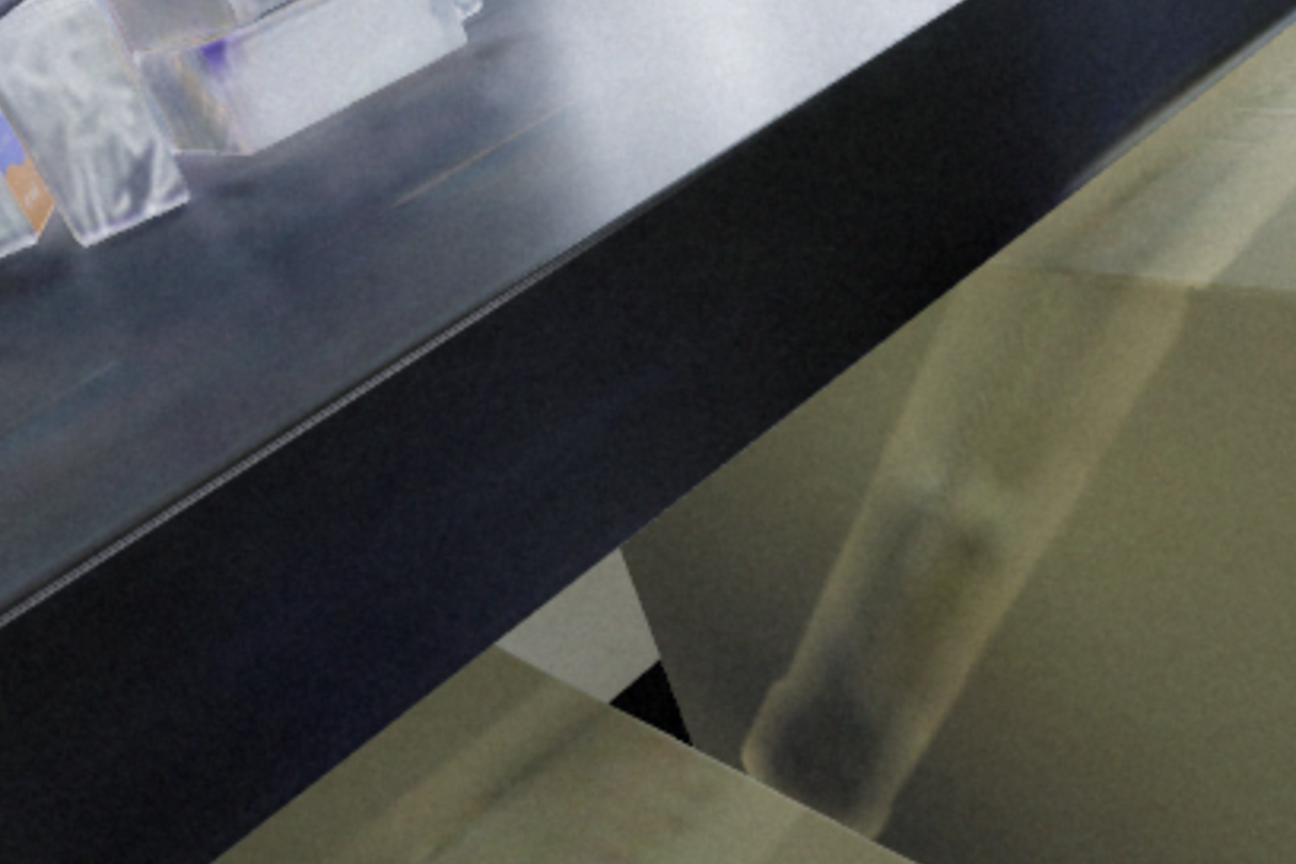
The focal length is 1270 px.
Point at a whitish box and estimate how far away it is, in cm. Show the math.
Pixel: (61, 109)
Edge pixels: (22, 145), (139, 87)
Apparent size = √((139 − 22)² + (145 − 87)²) = 131 px
Actual size ≈ 3.4 cm
Distance from the camera = focal length × actual size ÷ apparent size = 1270 × 3.4 ÷ 131 = 33.0 cm
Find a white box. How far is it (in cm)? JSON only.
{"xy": [258, 68], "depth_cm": 36.9}
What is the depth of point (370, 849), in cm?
30.6
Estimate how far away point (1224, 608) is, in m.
0.359
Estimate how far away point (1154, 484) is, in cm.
35.2
